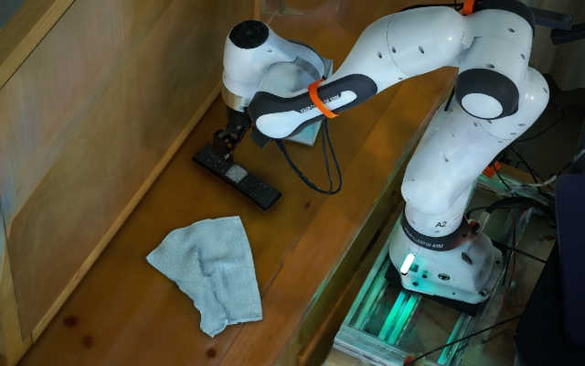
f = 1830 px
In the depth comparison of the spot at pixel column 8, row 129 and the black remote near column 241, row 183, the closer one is the spot at pixel column 8, row 129.
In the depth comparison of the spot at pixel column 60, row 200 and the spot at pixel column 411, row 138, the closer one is the spot at pixel column 60, row 200.
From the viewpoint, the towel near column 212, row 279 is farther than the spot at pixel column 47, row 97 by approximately 0.53 m.
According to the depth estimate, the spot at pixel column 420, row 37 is 3.00 m from the camera.
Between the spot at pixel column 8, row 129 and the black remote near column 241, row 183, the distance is 0.80 m.
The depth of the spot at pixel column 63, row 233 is 3.24 m.
